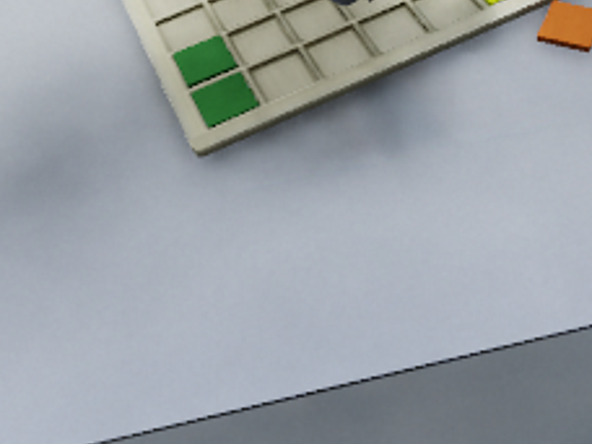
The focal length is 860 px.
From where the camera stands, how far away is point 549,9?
392 millimetres

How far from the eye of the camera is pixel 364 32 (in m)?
0.402

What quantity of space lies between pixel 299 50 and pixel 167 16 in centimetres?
7.7

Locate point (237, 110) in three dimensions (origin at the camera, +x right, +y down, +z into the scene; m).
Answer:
(-0.026, -0.051, 0.386)

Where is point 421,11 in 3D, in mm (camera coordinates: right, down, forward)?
(62, -103, 407)

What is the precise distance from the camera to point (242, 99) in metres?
0.389

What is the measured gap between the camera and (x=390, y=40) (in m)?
0.399

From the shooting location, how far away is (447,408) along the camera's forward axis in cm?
34.2

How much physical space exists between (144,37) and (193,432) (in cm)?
20.2

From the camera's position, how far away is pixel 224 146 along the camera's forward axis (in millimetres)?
383

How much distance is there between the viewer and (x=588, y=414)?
372 millimetres

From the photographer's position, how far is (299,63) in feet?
1.316
